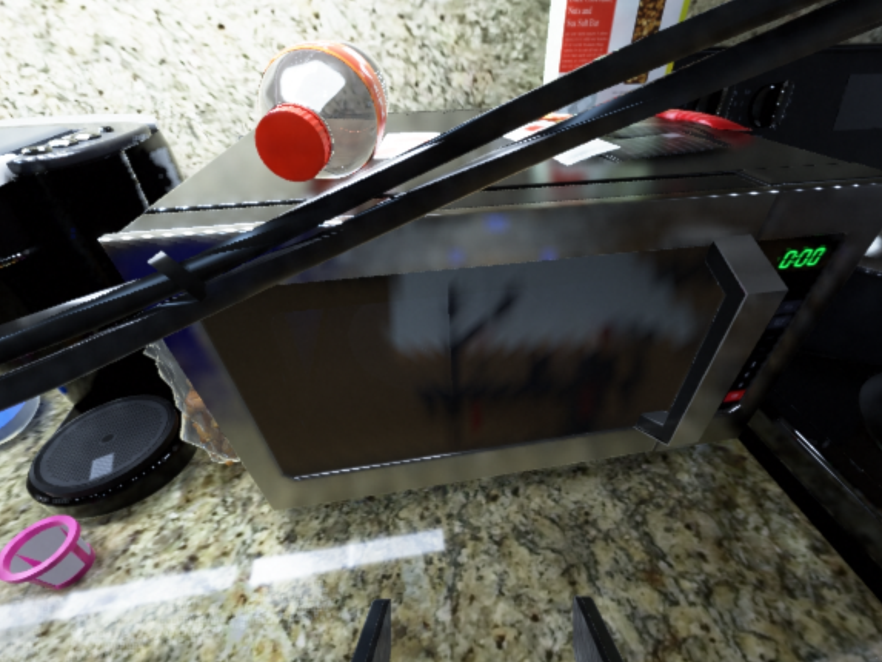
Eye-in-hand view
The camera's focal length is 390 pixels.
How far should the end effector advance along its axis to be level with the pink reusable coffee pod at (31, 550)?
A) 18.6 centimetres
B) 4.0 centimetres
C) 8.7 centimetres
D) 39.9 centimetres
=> A
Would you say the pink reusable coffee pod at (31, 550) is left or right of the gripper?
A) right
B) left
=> B
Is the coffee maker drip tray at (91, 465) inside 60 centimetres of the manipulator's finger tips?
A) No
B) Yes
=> B
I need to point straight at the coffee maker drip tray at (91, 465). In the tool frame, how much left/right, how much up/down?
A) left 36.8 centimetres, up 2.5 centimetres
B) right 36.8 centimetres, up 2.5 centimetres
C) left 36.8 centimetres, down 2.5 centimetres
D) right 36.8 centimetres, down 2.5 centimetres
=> C
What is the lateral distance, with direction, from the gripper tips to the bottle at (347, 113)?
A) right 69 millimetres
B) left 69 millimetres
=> B
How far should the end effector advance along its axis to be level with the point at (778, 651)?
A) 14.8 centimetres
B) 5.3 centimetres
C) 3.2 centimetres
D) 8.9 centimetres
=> A
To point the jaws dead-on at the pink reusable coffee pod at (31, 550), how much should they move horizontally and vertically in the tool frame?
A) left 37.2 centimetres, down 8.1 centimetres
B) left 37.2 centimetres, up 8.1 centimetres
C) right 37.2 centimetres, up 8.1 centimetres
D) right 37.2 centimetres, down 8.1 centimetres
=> A
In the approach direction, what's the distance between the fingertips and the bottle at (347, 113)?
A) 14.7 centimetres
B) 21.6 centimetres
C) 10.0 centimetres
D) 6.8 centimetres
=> D
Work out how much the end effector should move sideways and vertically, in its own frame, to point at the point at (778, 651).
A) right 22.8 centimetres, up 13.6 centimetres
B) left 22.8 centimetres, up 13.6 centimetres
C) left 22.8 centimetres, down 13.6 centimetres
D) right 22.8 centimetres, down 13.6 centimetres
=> D
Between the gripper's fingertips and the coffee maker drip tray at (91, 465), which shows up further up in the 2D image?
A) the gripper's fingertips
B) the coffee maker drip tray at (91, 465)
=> B
